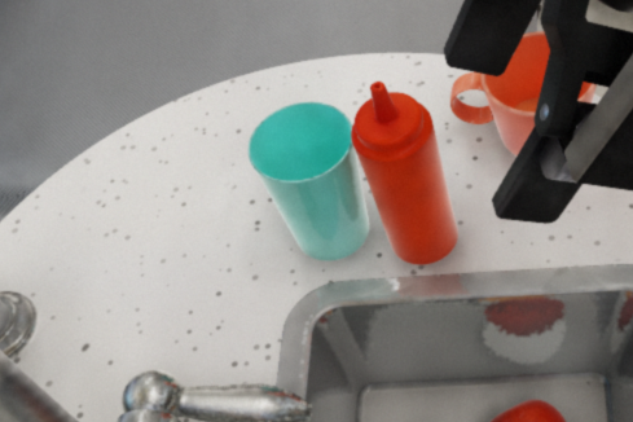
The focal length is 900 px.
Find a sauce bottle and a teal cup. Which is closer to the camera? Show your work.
Sauce bottle: at (416, 187), depth ≈ 38.6 cm
Teal cup: at (312, 144), depth ≈ 43.5 cm
Depths: 38.6 < 43.5
Closer to the camera: sauce bottle
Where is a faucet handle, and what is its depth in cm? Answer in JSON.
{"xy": [240, 407], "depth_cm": 36.7}
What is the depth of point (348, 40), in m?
0.664
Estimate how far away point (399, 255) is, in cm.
43.9
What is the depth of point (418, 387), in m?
0.478
